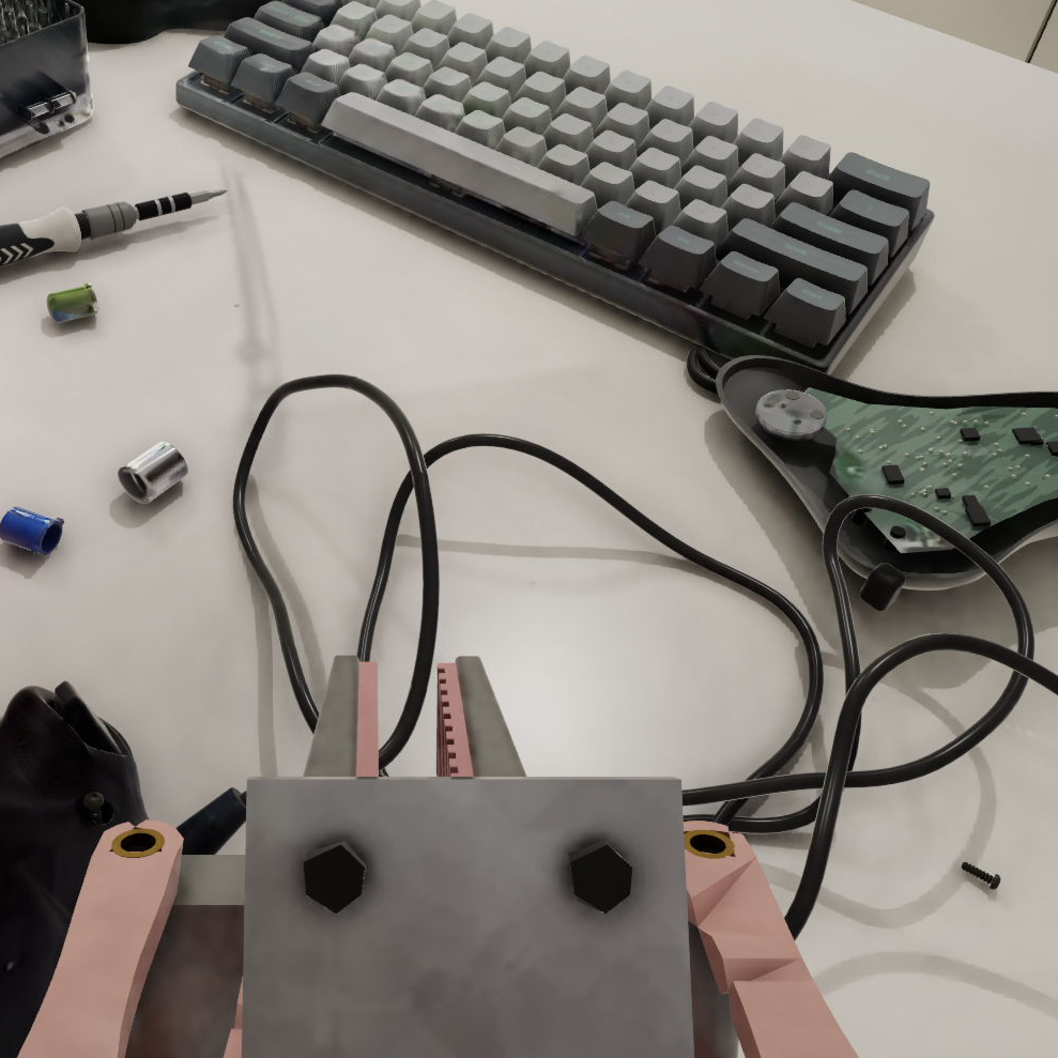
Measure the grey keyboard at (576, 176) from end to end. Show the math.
Physical size: about 29.4 cm
Endpoints: (201, 40), (890, 291)
Apparent size = sqrt((890 - 201)^2 + (291 - 40)^2) = 733 px
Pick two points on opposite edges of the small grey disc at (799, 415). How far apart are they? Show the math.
Physical size: about 2.1 cm
Endpoints: (755, 415), (826, 415)
Apparent size = 826 - 755 = 71 px
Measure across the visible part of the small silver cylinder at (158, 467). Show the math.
Physical size: about 1.9 cm
Endpoints: (126, 490), (180, 453)
Apparent size = sqrt((180 - 126)^2 + (490 - 453)^2) = 65 px
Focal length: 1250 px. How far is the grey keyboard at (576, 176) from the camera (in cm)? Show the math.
Distance from the camera = focal length * physical size / apparent size = 1250 * 29.4 / 733 = 50.1 cm
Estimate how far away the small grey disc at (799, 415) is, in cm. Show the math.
Distance from the camera = focal length * physical size / apparent size = 1250 * 2.1 / 71 = 37.0 cm
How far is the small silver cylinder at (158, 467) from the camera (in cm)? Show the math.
Distance from the camera = focal length * physical size / apparent size = 1250 * 1.9 / 65 = 36.5 cm
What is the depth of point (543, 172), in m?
0.469
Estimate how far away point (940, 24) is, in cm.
166.7
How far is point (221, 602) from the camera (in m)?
0.346
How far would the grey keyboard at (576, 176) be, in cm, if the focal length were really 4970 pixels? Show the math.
Distance from the camera = focal length * physical size / apparent size = 4970 * 29.4 / 733 = 199.3 cm
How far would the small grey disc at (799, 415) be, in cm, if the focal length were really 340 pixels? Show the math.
Distance from the camera = focal length * physical size / apparent size = 340 * 2.1 / 71 = 10.1 cm
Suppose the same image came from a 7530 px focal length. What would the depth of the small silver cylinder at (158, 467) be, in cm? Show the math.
Distance from the camera = focal length * physical size / apparent size = 7530 * 1.9 / 65 = 220.1 cm
